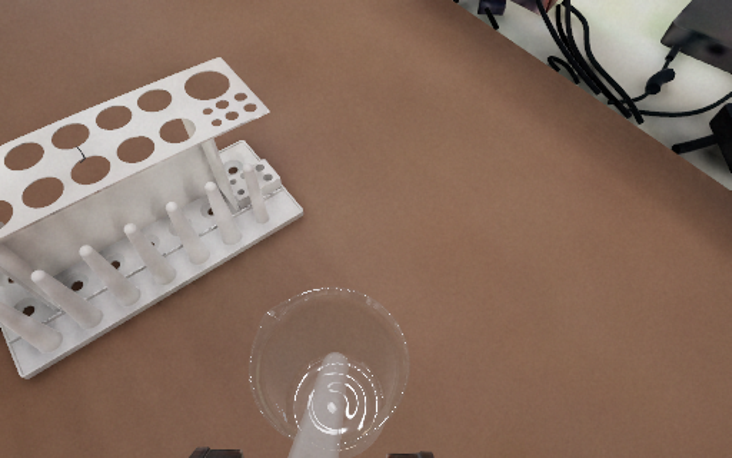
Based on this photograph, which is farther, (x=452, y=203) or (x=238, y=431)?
(x=452, y=203)

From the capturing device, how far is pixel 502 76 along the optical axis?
48.2cm

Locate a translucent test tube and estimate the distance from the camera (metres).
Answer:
[320, 434], 0.167 metres

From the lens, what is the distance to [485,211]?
1.297 feet

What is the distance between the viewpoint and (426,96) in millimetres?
470

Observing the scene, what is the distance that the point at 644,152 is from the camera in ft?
1.388

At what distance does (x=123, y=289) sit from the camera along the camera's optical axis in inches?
12.68

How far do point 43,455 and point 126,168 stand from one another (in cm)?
18.6

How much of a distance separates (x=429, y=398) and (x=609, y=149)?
0.288 m

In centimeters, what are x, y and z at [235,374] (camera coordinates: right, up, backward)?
(-9.0, -10.0, -31.7)

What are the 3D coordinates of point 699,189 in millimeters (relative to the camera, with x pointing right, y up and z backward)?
(289, 34, -401)

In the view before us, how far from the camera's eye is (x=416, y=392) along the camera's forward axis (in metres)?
0.313

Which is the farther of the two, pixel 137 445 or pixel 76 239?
pixel 76 239

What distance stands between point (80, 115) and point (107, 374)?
0.176m

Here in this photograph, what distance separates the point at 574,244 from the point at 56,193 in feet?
1.435

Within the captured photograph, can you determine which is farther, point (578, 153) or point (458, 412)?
point (578, 153)

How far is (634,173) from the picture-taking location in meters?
0.416

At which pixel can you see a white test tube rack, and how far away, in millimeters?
(62, 325), 328 millimeters

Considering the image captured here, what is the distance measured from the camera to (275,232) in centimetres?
37.9
